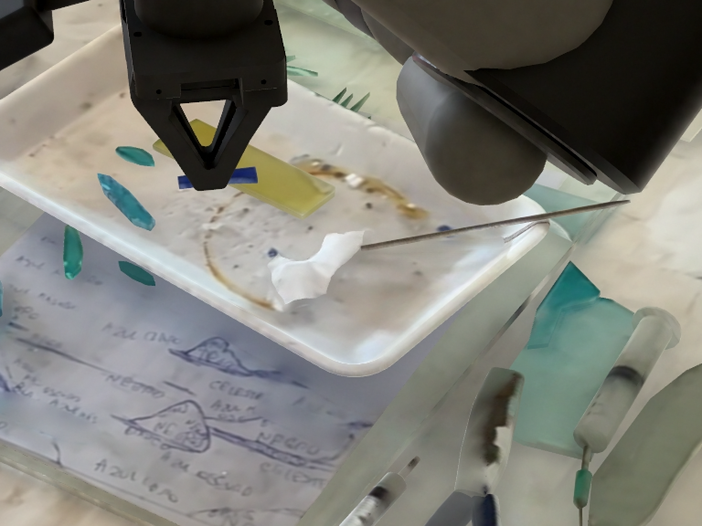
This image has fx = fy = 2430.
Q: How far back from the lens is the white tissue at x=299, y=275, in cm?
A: The distance between the lens and the white tissue at x=299, y=275 is 112.4cm.
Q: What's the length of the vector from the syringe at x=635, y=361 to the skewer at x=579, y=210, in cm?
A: The distance from the syringe at x=635, y=361 to the skewer at x=579, y=210 is 9.5cm.
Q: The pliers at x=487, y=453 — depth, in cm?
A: The z-distance from the camera to the pliers at x=487, y=453 is 103.2cm.
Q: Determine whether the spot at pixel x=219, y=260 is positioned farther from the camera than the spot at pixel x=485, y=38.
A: Yes.
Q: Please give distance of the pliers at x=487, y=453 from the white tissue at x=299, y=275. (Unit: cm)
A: A straight line from the pliers at x=487, y=453 to the white tissue at x=299, y=275 would be 14.5cm long.
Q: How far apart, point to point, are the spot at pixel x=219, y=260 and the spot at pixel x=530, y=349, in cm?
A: The direct distance between the spot at pixel x=219, y=260 and the spot at pixel x=530, y=349 works out to 15.5cm.
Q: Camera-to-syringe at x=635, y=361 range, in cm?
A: The camera sees the syringe at x=635, y=361 at a depth of 107.2cm.
